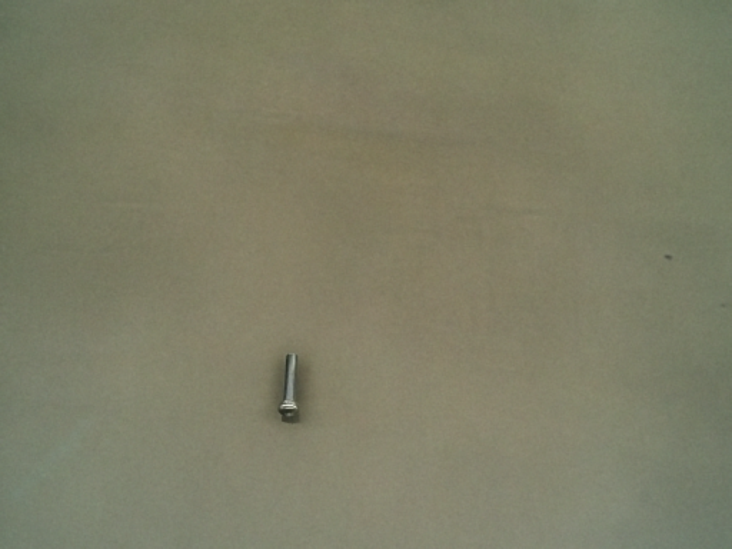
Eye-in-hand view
**Question:** How much farther off is the surface at (x=459, y=205) than the screw seen at (x=292, y=405)?
**Answer:** around 71 millimetres

**Question:** The surface at (x=498, y=508) — depth?
**Answer:** around 281 millimetres

**Question:** Give me the range from the camera to the surface at (x=238, y=445).
**Answer:** around 297 millimetres

